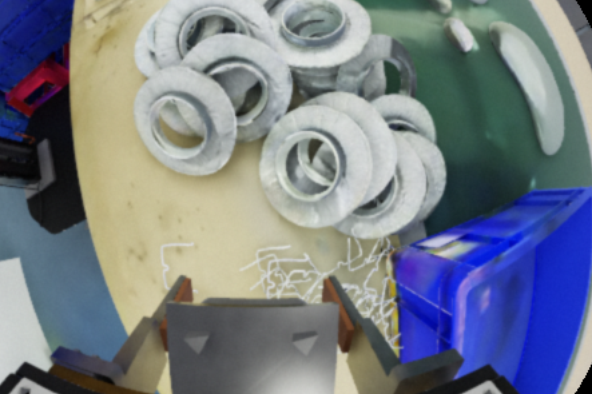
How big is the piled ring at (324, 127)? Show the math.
True size: about 12.4 cm
Opposite edges: (288, 220), (341, 113)
Size in the image = sqrt((341 - 288)^2 + (220 - 113)^2) = 119 px
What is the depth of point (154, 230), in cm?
29.9
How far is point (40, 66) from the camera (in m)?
0.616
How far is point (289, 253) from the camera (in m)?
0.293
